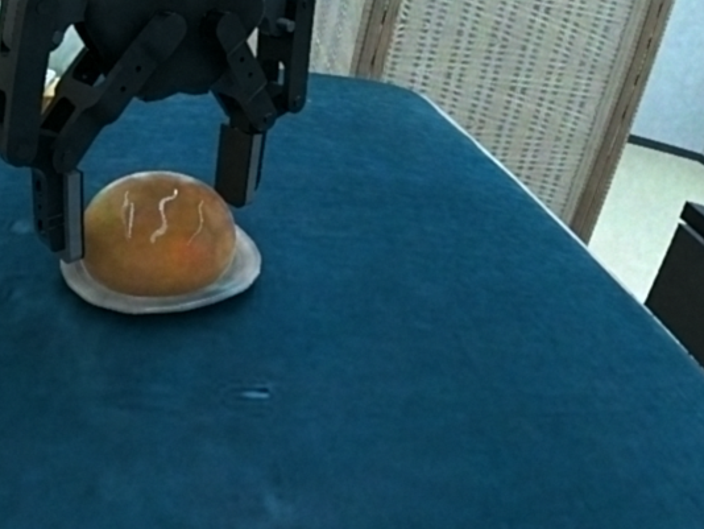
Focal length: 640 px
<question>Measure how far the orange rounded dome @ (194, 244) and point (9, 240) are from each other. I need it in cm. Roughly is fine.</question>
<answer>12</answer>
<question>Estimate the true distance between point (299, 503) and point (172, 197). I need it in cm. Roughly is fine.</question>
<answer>14</answer>
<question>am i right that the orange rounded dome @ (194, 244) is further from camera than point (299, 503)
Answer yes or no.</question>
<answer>yes</answer>
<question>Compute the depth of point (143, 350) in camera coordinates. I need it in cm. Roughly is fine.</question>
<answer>23</answer>
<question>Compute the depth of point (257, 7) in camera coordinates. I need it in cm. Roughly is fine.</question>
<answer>25</answer>
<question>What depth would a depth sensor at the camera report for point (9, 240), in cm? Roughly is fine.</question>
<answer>29</answer>
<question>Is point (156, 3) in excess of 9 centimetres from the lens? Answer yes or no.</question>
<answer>yes</answer>
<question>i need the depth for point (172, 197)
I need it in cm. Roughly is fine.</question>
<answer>25</answer>
